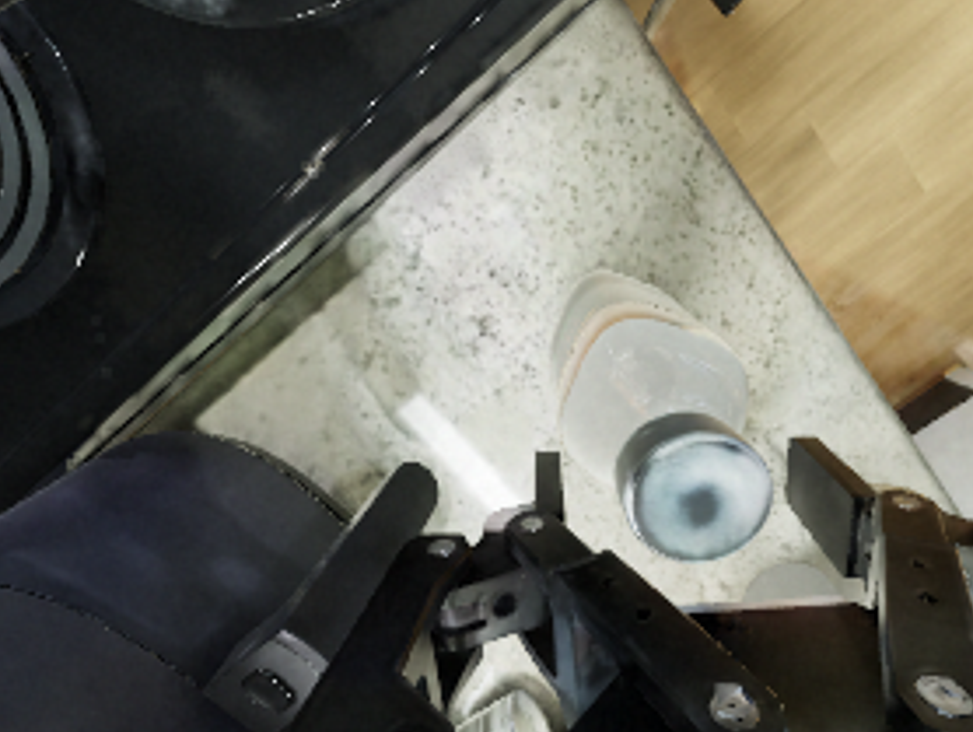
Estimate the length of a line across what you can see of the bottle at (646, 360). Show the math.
Physical size ≈ 6.4 cm
Edge pixels: (556, 398), (713, 332)
Size in the image = √((713 − 556)² + (398 − 332)²) = 170 px
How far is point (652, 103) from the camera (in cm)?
30.9
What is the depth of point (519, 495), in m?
0.377
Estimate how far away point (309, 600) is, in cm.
23.2
